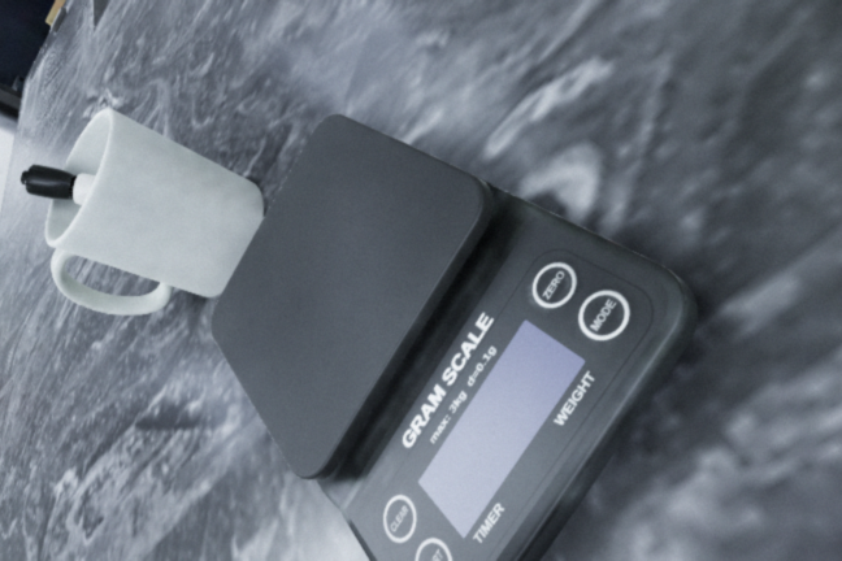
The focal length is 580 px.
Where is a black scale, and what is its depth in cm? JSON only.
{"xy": [504, 353], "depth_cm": 18.3}
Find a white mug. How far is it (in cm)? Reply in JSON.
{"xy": [189, 224], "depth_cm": 31.8}
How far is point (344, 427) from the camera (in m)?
0.204
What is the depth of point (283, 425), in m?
0.229
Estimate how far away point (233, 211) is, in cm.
33.6
